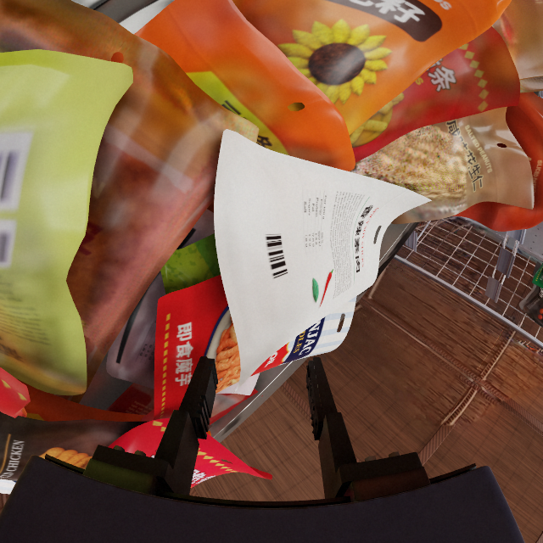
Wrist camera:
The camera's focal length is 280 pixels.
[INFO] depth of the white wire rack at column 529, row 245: 64.7 cm.
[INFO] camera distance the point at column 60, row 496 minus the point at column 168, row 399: -11.4 cm.
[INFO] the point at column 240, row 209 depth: 12.6 cm.
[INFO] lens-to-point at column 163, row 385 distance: 14.6 cm.
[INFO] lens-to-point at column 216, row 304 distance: 16.0 cm.
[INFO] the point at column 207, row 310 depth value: 15.3 cm.
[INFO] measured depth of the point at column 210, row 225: 19.4 cm.
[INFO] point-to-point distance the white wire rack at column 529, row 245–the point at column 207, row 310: 105.0 cm.
